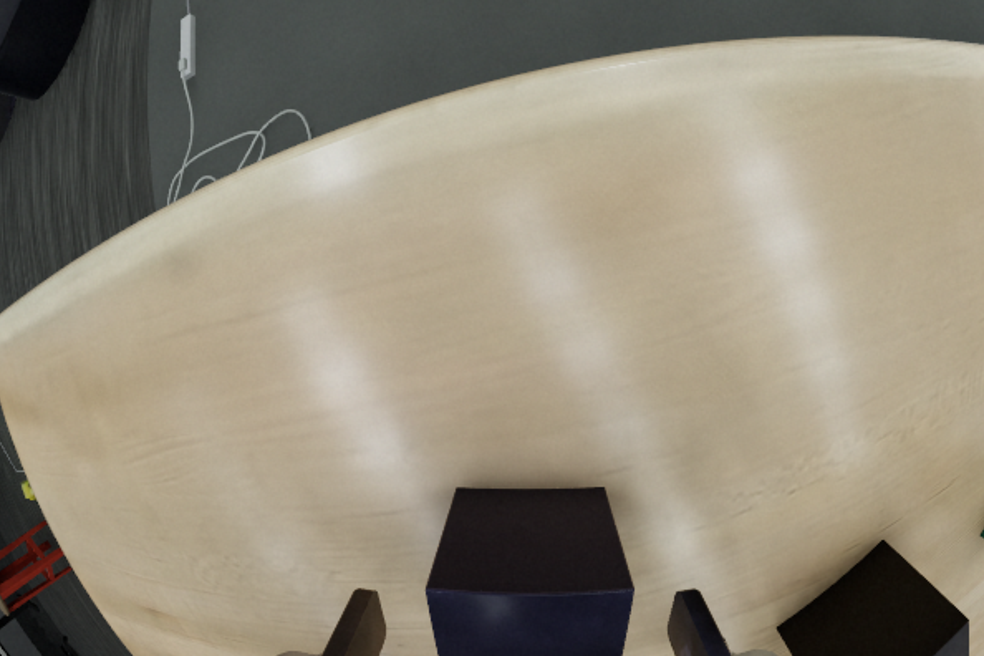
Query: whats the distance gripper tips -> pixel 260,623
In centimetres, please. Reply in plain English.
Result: Something like 15.3 centimeters.
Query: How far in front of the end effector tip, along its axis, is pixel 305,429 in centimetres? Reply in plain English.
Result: 2.3 centimeters ahead.
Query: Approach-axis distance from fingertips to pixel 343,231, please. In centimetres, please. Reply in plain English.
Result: Looks like 2.3 centimeters.
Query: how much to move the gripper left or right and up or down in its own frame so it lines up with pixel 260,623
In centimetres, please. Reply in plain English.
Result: It's 13.1 centimeters left and 7.5 centimeters down.
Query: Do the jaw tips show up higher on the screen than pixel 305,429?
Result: No.
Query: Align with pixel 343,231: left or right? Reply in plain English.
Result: Left, that's it.
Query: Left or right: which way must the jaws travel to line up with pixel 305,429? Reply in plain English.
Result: Left!
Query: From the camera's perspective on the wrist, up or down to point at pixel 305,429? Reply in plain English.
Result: The answer is up.
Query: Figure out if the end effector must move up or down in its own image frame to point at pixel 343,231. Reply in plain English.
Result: Nudge it up.
